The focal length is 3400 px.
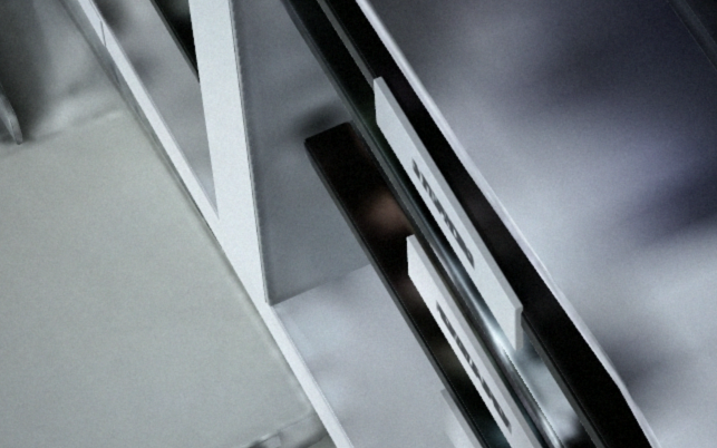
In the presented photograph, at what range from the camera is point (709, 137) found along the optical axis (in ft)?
1.944

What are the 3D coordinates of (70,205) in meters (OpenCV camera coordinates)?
(-0.107, -0.007, 1.264)

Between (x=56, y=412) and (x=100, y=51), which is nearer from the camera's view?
(x=56, y=412)

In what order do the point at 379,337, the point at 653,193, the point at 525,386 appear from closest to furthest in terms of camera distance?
the point at 653,193 < the point at 525,386 < the point at 379,337

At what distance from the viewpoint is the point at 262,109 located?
2.728 ft

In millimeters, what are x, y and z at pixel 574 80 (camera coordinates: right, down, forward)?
(38, -25, 601)

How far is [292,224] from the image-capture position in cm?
87.6

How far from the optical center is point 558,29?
0.607 meters

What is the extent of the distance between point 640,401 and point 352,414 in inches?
12.78

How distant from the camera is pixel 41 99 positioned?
4.275ft

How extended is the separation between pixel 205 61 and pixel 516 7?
247 millimetres

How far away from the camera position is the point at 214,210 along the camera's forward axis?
921 millimetres

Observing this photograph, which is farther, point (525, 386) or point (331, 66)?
point (331, 66)

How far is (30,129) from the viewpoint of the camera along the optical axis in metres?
1.293

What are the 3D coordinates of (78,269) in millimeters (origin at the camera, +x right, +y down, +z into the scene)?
(-102, 16, 1242)

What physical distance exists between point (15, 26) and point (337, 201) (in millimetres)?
517

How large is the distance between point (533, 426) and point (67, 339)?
0.449 m

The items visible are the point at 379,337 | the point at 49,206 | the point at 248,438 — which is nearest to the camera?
the point at 379,337

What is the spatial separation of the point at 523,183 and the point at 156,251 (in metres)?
0.663

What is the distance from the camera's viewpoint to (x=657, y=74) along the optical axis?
1.973ft

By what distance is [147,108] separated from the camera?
0.952 m

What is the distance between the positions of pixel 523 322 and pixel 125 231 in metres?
0.601
